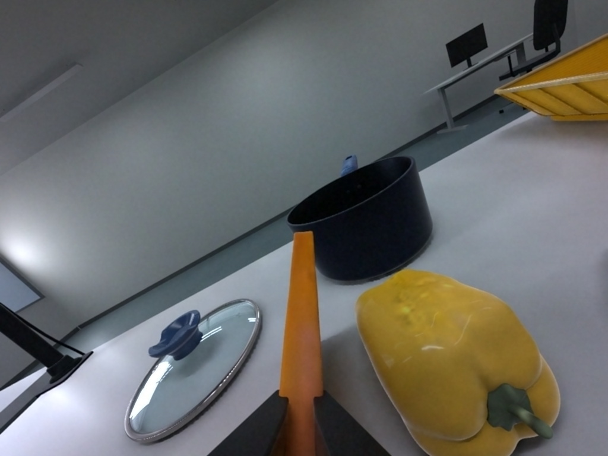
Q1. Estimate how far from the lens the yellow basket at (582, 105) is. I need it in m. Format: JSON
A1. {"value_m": 0.279}

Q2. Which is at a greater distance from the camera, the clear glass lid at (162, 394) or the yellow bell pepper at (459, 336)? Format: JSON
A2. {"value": "clear glass lid"}

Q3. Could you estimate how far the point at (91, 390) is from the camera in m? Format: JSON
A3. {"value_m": 0.336}

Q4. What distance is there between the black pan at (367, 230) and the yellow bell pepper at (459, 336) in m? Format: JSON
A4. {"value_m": 0.130}

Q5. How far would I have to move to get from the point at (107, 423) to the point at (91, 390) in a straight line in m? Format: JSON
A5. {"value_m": 0.136}

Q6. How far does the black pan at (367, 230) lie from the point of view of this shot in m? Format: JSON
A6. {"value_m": 0.207}

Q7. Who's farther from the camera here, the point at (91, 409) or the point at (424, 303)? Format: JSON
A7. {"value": "point at (91, 409)"}

